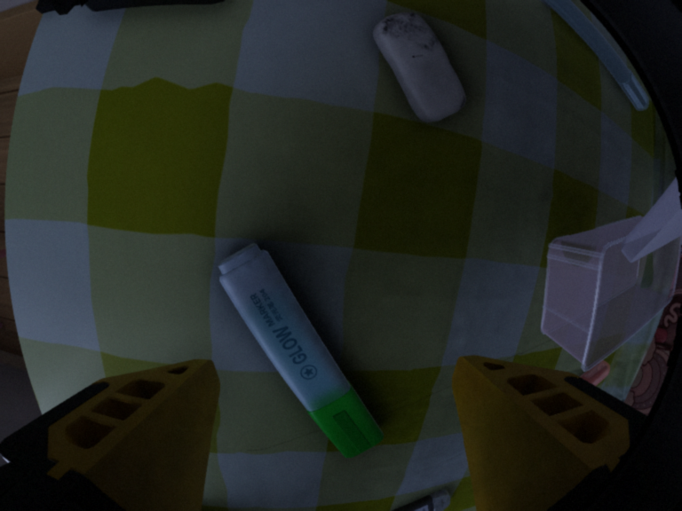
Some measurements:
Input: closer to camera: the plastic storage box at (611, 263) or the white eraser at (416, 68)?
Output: Looking at the plastic storage box at (611, 263) and the white eraser at (416, 68), what sits nearer the lens is the white eraser.
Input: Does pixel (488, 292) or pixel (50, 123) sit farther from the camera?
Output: When pixel (488, 292) and pixel (50, 123) are compared by camera distance, the farther is pixel (488, 292).
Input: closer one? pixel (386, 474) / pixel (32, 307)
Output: Of pixel (386, 474) and pixel (32, 307), the lower depth value goes to pixel (32, 307).
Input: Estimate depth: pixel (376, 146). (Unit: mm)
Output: Along the camera's viewing axis, pixel (376, 146) is 118mm out.
